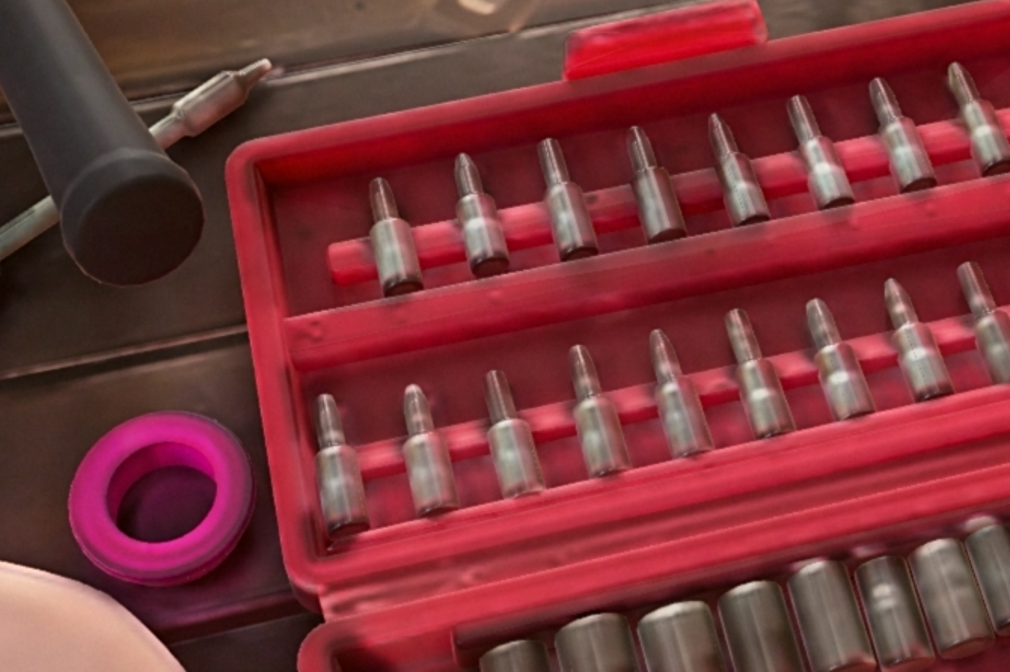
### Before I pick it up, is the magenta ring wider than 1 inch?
yes

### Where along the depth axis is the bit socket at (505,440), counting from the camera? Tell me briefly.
It's about 17.9 inches away.

